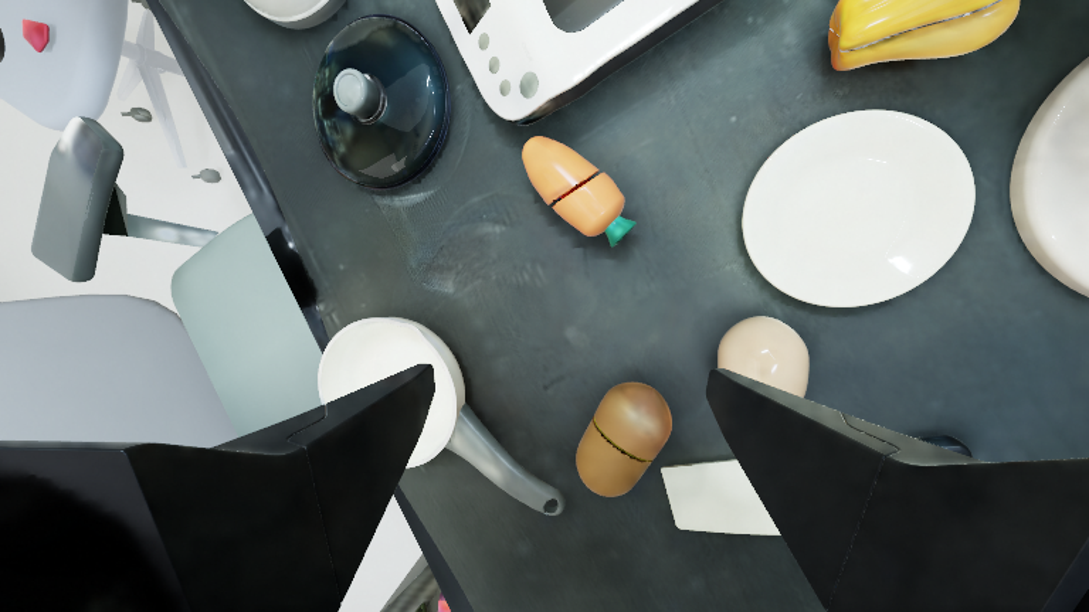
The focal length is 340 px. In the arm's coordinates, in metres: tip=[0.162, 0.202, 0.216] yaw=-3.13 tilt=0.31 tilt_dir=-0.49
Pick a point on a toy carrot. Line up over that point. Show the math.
Toy carrot: pixel (593, 214)
Where the gripper would land: (607, 315)
Gap right in the image ≈ -0.008 m
Gap up in the image ≈ 0.062 m
Image right, in the arm's axes = (cos(yaw), sin(yaw)) = (cos(-3.13), sin(-3.13)) = (-1.000, -0.012)
Image up, in the arm's axes = (-sin(yaw), cos(yaw)) = (0.012, -1.000)
Move = gap right × image right + gap up × image up = -0.008 × (-1.000, -0.012) + 0.062 × (0.012, -1.000) = (0.009, -0.062) m
Goal = tip + move = (0.162, 0.202) + (0.009, -0.062) = (0.171, 0.140) m
Length of the move = √(0.009² + (-0.062)²) = 0.063 m
Lined up already (within 0.02 m)? 0.063 ≥ 0.02, so no
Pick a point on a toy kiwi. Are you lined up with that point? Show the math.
Toy kiwi: pixel (641, 421)
Where the gripper would land: (607, 315)
Gap right in the image ≈ 0.024 m
Gap up in the image ≈ -0.050 m
Image right, in the arm's axes = (cos(yaw), sin(yaw)) = (cos(-3.13), sin(-3.13)) = (-1.000, -0.012)
Image up, in the arm's axes = (-sin(yaw), cos(yaw)) = (0.012, -1.000)
Move = gap right × image right + gap up × image up = 0.024 × (-1.000, -0.012) + (-0.050) × (0.012, -1.000) = (-0.025, 0.050) m
Goal = tip + move = (0.162, 0.202) + (-0.025, 0.050) = (0.137, 0.252) m
Length of the move = √((-0.025)² + 0.050²) = 0.056 m
Lined up (within 0.02 m)? 0.056 ≥ 0.02, so no
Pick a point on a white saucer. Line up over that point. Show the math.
White saucer: pixel (835, 216)
Where the gripper would land: (607, 315)
Gap right in the image ≈ 0.119 m
Gap up in the image ≈ 0.064 m
Image right, in the arm's axes = (cos(yaw), sin(yaw)) = (cos(-3.13), sin(-3.13)) = (-1.000, -0.012)
Image up, in the arm's axes = (-sin(yaw), cos(yaw)) = (0.012, -1.000)
Move = gap right × image right + gap up × image up = 0.119 × (-1.000, -0.012) + 0.064 × (0.012, -1.000) = (-0.118, -0.065) m
Goal = tip + move = (0.162, 0.202) + (-0.118, -0.065) = (0.044, 0.137) m
Length of the move = √((-0.118)² + (-0.065)²) = 0.135 m
Lined up already (within 0.02 m)? 0.135 ≥ 0.02, so no
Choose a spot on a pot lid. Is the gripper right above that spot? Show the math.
Pot lid: pixel (376, 102)
Where the gripper would land: (607, 315)
Gap right in the image ≈ -0.159 m
Gap up in the image ≈ 0.138 m
Image right, in the arm's axes = (cos(yaw), sin(yaw)) = (cos(-3.13), sin(-3.13)) = (-1.000, -0.012)
Image up, in the arm's axes = (-sin(yaw), cos(yaw)) = (0.012, -1.000)
Move = gap right × image right + gap up × image up = -0.159 × (-1.000, -0.012) + 0.138 × (0.012, -1.000) = (0.161, -0.136) m
Goal = tip + move = (0.162, 0.202) + (0.161, -0.136) = (0.323, 0.066) m
Length of the move = √(0.161² + (-0.136)²) = 0.211 m
Lined up (within 0.02 m)? 0.211 ≥ 0.02, so no
